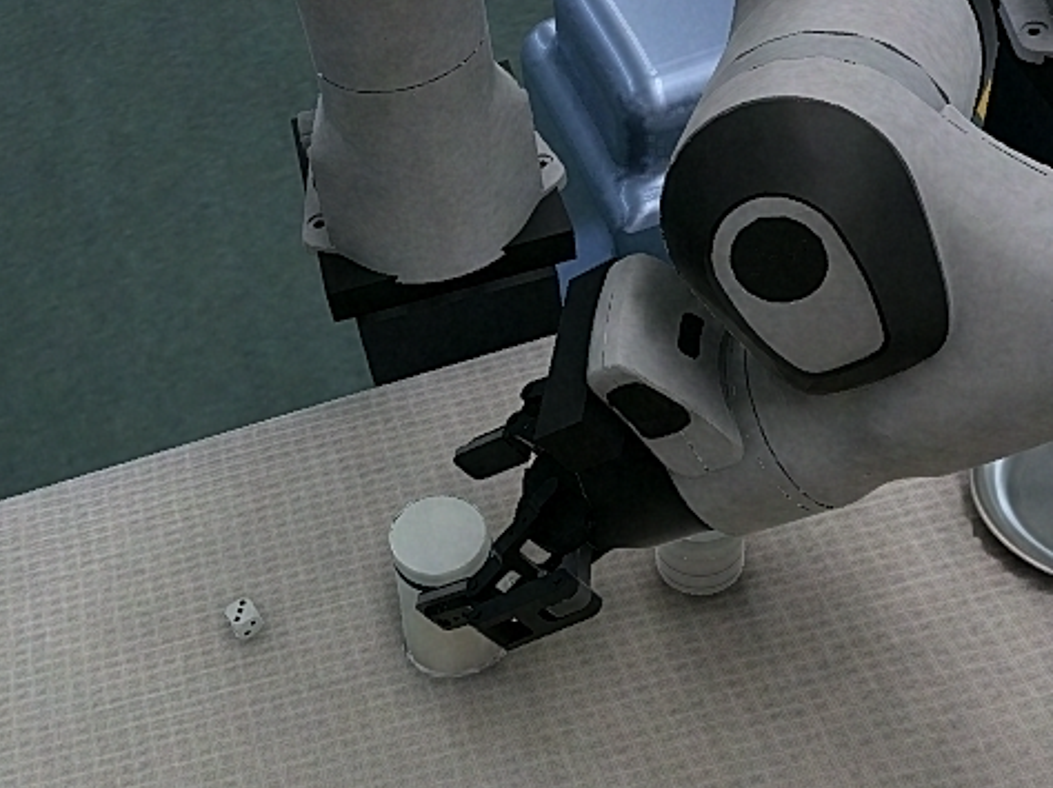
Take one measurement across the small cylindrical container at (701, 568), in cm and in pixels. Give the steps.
True size ≈ 4.5 cm
Edges: (659, 572), (743, 565)
Size in the image = sqrt((743 - 659)^2 + (572 - 565)^2) = 84 px
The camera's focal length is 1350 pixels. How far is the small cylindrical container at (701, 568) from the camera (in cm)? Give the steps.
Depth = focal length * true size / size in the image = 1350 * 4.5 / 84 = 72.3 cm
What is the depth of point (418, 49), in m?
0.78
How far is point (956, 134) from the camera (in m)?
0.45
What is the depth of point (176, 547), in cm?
84.1
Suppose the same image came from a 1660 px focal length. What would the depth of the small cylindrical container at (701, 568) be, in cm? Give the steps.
Depth = focal length * true size / size in the image = 1660 * 4.5 / 84 = 88.9 cm
